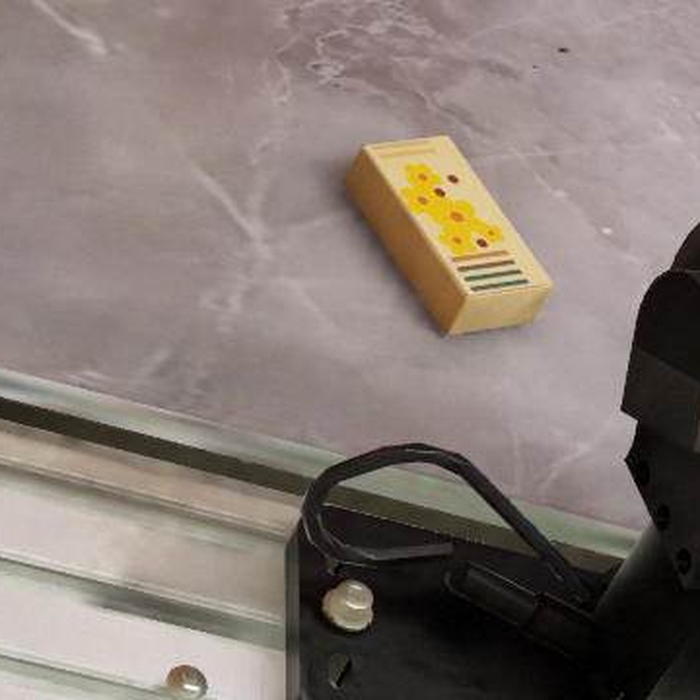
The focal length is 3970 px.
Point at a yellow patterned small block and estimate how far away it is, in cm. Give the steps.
Pixel: (405, 205)
Endpoints: (381, 142), (511, 325)
Span in pixels = √((511 - 381)² + (325 - 142)²) = 224 px
Actual span ≈ 6.0 cm
Depth = focal length × actual span / span in pixels = 3970 × 6.0 / 224 = 106.3 cm
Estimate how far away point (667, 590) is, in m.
0.908
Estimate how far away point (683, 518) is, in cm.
88.3
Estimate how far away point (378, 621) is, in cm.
93.1
